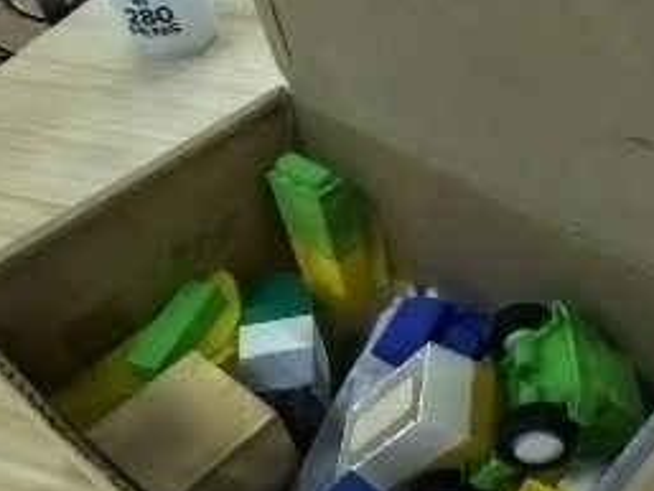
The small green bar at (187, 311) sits 349 millimeters from the camera.
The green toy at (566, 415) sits 237 millimeters from the camera.
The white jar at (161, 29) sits 601 millimeters from the camera.
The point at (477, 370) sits 270 millimeters from the camera.
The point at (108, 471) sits 235 millimeters from the camera.
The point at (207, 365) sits 316 millimeters from the camera.
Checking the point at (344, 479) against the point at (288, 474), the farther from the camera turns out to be the point at (288, 474).
